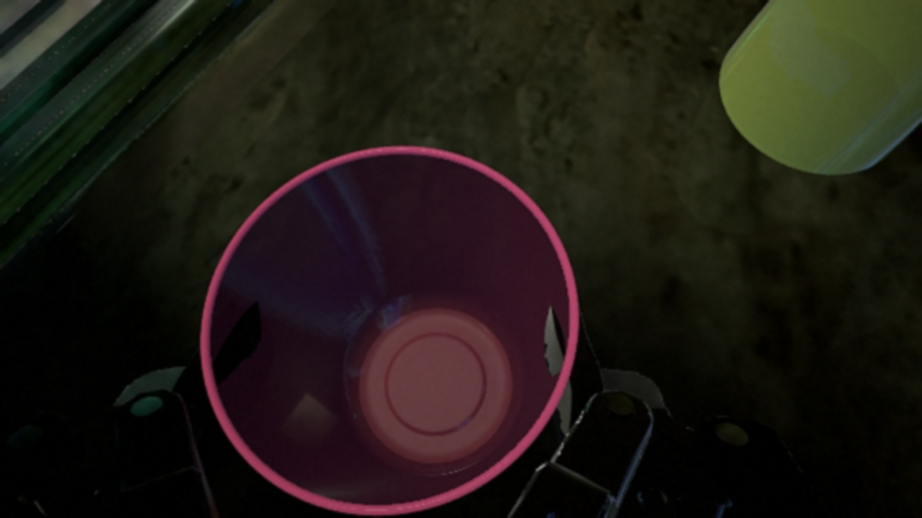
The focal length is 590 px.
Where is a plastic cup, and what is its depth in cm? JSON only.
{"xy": [372, 276], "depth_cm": 18.1}
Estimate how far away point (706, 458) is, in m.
0.101
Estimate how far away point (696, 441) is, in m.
0.104
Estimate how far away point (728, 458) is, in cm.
9.8
